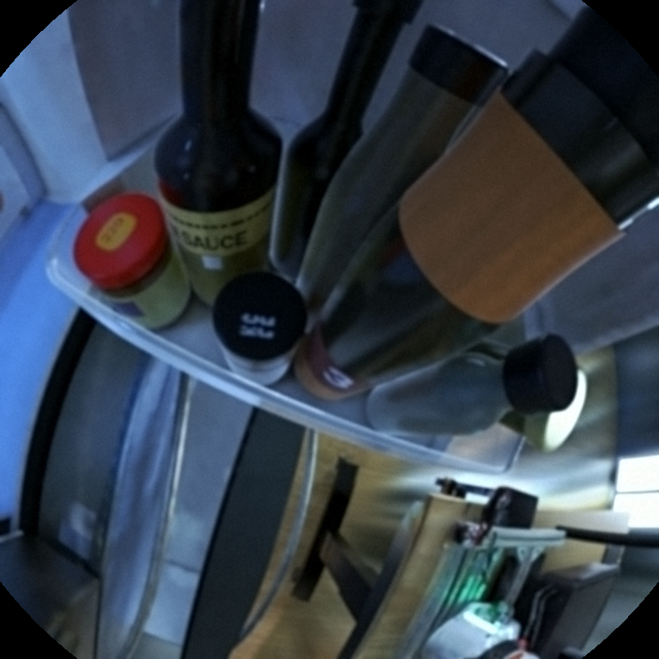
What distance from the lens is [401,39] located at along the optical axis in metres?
0.10

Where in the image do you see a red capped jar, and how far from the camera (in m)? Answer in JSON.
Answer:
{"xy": [117, 264], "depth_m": 0.122}

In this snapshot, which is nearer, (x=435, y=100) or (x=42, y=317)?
(x=435, y=100)

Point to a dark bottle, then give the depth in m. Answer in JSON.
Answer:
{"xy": [231, 211], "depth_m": 0.117}

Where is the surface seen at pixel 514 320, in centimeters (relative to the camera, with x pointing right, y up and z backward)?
(14.2, 0.7, -18.8)

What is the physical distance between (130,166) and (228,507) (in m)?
0.52

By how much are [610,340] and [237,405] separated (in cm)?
96.7

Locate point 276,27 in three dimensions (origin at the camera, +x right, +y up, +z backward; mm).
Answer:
(-35, 197, -109)

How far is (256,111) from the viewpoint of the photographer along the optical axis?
0.10 meters

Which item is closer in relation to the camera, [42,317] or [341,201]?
[341,201]

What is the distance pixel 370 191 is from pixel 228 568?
605 millimetres

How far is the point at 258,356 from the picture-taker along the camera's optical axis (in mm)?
129

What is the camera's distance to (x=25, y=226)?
8.90 inches

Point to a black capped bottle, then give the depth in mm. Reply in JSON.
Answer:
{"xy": [553, 371], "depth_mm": 79}

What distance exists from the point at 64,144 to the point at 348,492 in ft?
3.71

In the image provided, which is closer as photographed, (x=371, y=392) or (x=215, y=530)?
(x=371, y=392)

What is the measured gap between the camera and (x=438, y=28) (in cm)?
4.2

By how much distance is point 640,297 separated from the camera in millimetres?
95

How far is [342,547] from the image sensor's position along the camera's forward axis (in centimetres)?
65.0

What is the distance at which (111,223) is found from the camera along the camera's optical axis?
0.421ft
